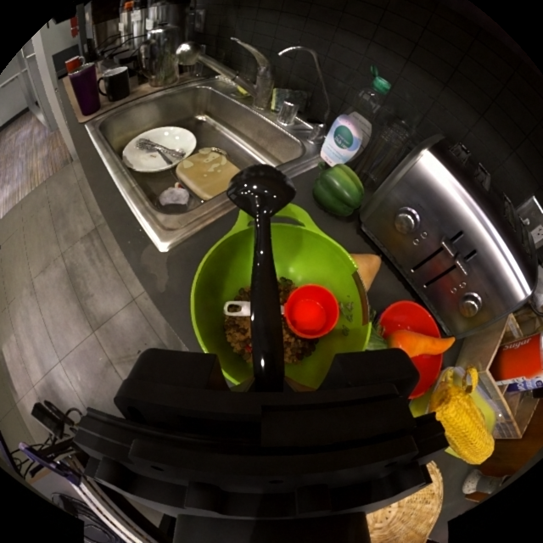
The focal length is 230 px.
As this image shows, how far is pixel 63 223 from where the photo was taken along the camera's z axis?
1.13 metres

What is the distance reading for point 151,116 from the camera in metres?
0.54

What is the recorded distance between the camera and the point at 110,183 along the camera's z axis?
0.34m

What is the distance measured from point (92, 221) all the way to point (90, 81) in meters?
1.11

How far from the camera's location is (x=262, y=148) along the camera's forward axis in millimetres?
586

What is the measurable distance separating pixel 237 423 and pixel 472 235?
34.5cm

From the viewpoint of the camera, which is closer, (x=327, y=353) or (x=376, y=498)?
(x=376, y=498)

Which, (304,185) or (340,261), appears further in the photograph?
(304,185)

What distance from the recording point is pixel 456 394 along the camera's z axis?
0.616ft

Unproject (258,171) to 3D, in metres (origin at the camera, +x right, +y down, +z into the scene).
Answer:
(-0.011, -0.083, 0.180)

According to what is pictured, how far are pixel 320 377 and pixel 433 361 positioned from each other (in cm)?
20.5

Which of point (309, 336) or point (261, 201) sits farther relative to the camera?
point (309, 336)

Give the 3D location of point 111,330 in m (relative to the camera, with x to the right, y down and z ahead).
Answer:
(-0.828, 0.305, 0.972)

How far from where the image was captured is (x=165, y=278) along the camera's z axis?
0.29 metres

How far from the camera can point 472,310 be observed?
24.8 cm

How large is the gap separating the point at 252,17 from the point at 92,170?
0.68 m

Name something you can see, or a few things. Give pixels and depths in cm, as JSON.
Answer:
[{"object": "silver toaster", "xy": [428, 209], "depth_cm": 26.1}, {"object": "black ladle", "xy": [262, 202], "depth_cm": 17.2}, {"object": "green bell pepper", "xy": [331, 193], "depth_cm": 35.1}]

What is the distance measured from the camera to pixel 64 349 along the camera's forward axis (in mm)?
849
